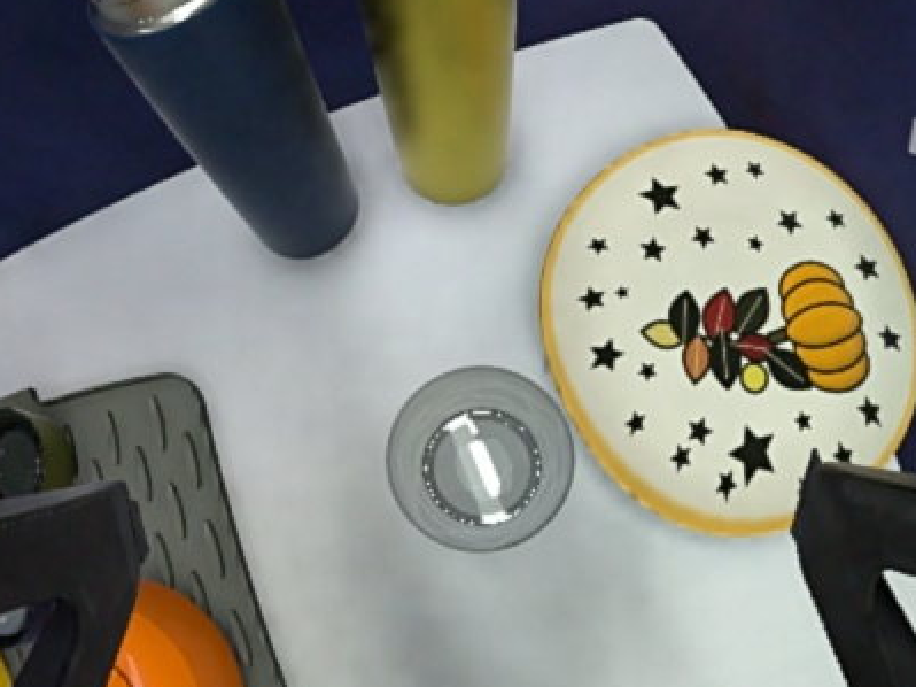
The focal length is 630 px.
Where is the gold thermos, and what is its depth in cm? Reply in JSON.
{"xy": [418, 21], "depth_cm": 21.0}
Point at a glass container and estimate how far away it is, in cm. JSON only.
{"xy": [478, 451], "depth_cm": 30.4}
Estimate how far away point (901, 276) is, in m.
0.300
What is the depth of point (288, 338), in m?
0.335
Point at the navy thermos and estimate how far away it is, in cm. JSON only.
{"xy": [226, 49], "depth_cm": 18.6}
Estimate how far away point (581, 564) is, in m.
0.291
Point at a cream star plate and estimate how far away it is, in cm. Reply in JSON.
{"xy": [676, 350], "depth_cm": 31.7}
